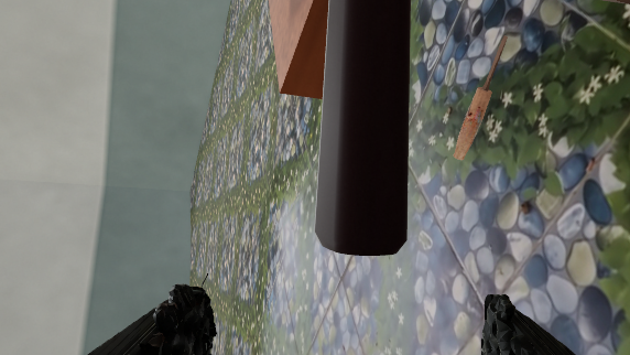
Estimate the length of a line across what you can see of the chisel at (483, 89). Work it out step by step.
Actual size: about 18.8 cm
Endpoints: (459, 159), (501, 40)
Size in the image = sqrt((501 - 459)^2 + (159 - 40)^2) = 126 px
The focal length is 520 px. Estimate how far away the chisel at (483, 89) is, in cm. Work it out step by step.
Distance = focal length * actual size / size in the image = 520 * 18.8 / 126 = 77.6 cm
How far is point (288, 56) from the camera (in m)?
0.20
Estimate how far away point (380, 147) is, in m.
0.11
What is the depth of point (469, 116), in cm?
78.3
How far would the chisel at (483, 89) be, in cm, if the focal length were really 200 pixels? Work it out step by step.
Distance = focal length * actual size / size in the image = 200 * 18.8 / 126 = 29.8 cm
